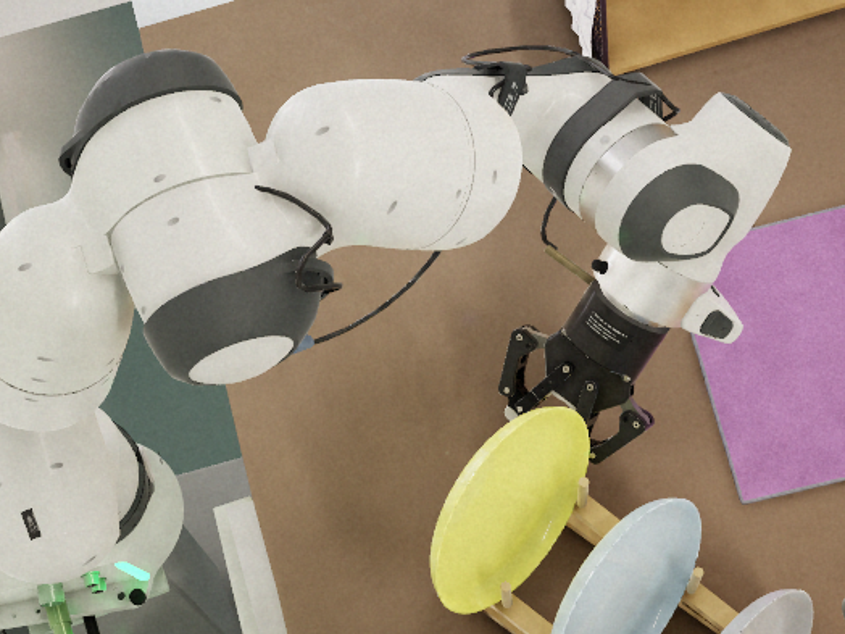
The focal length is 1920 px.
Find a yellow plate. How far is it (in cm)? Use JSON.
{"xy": [523, 479], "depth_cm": 153.6}
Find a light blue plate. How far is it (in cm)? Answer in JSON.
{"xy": [631, 589], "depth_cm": 154.8}
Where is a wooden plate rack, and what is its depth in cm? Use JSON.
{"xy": [518, 625], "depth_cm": 157.7}
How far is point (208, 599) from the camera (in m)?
2.160
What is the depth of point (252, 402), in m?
1.725
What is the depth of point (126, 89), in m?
1.200
